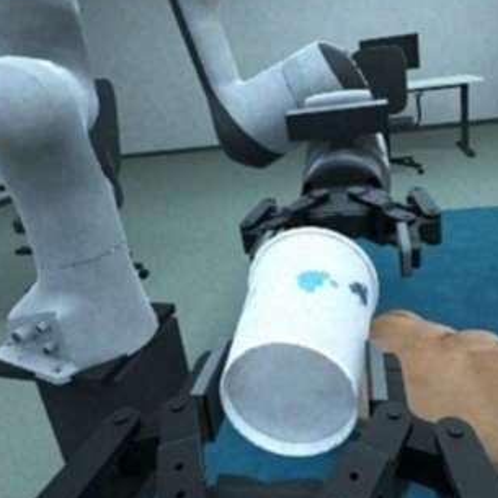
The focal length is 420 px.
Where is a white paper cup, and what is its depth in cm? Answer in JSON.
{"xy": [293, 330], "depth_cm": 15.7}
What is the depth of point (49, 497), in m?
0.120
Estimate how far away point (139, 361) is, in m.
0.571
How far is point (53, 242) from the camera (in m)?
0.511
